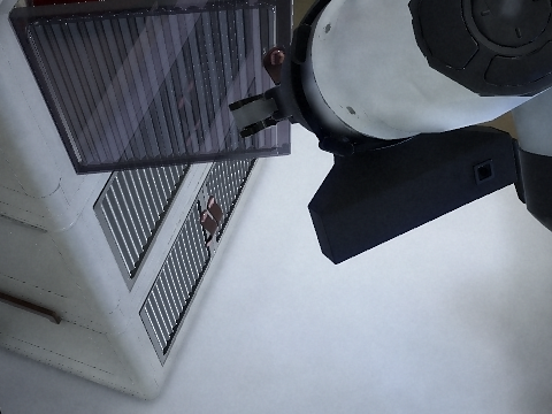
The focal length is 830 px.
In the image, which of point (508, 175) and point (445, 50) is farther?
point (508, 175)

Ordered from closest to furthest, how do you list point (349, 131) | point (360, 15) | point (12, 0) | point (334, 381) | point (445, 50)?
point (445, 50), point (360, 15), point (349, 131), point (12, 0), point (334, 381)

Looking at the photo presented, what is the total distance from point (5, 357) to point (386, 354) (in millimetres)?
580

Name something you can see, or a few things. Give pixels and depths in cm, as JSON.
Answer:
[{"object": "cabinet tier", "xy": [114, 220], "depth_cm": 87.1}]

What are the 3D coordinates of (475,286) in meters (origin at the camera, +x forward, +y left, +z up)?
(1.304, -0.316, -0.126)

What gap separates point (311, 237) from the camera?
4.448 feet

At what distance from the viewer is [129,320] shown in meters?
1.000

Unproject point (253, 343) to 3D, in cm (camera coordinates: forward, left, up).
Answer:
(126.9, 3.4, -20.8)

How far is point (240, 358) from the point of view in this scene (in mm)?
1257

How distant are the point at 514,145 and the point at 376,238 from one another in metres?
0.108

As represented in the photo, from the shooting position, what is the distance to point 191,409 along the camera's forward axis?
1220 mm

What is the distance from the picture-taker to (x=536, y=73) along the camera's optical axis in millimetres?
320

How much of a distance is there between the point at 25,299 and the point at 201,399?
0.344 metres

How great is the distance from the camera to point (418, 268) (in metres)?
1.323

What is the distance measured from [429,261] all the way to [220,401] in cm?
39.9

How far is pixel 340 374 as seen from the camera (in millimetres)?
1240

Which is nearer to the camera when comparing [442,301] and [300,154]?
[442,301]

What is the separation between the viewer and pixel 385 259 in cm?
133.3
